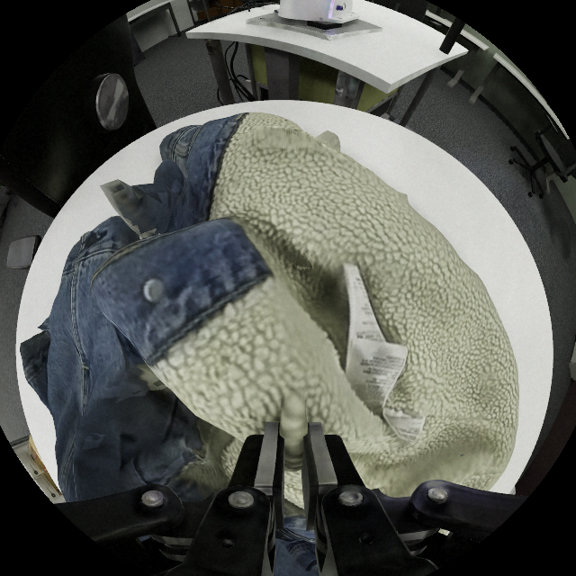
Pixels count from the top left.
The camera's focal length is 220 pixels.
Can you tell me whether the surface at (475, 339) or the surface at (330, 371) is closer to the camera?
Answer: The surface at (330, 371)
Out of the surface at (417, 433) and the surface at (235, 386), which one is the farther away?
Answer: The surface at (417, 433)
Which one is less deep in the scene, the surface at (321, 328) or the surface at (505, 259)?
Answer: The surface at (321, 328)
